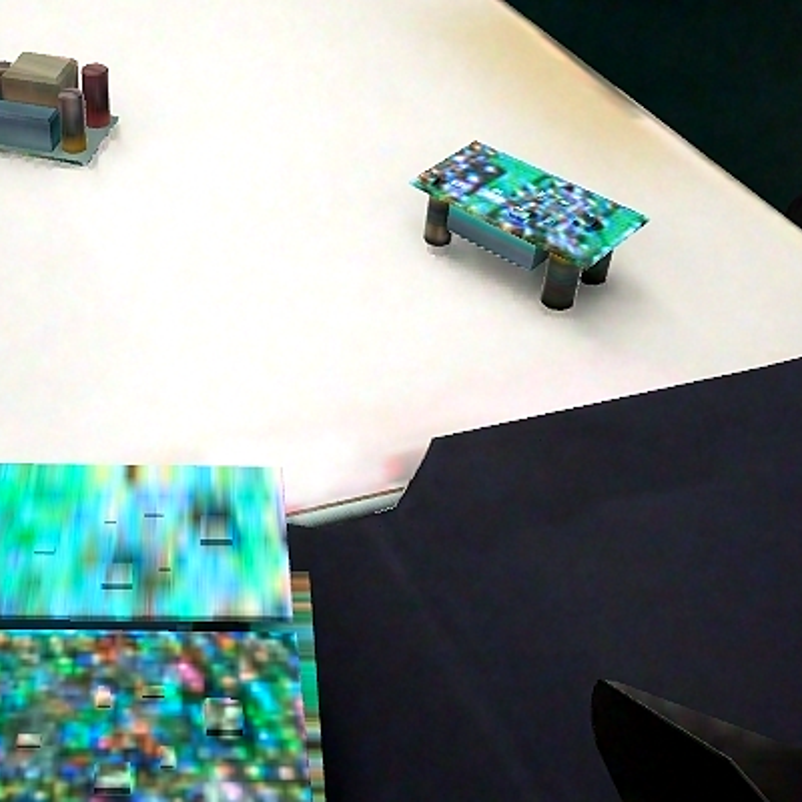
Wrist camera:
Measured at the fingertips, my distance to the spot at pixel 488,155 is 28.4 cm.
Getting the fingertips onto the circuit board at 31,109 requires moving 6.1 cm to the left, 7.8 cm up and 30.5 cm forward.
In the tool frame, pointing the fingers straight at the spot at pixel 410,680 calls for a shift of 3.7 cm to the right and 3.9 cm down.
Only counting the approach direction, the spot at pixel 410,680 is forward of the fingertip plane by 9.8 cm.
